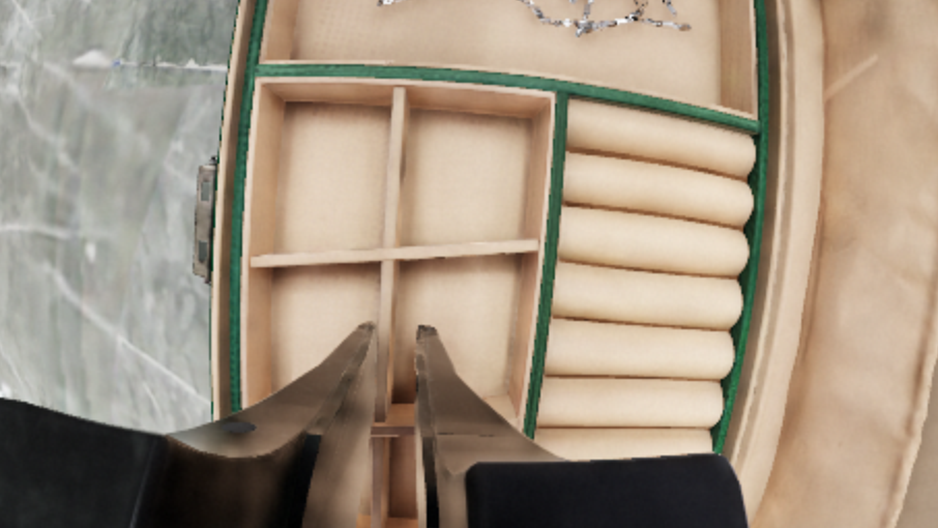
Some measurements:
What distance along the pointing axis separates the jaws from pixel x=187, y=158?
A) 1.5 in
B) 2.9 in
C) 6.0 in
D) 0.7 in
B

From the fingertips, how far forward (along the gripper axis) is pixel x=694, y=193?
1.0 in

Within 1.5 in, is the end effector aimed at pixel x=694, y=193?
A) No
B) Yes
A

distance left right from fingers to pixel x=187, y=158?
A) 3.7 in right
B) 3.7 in left
B

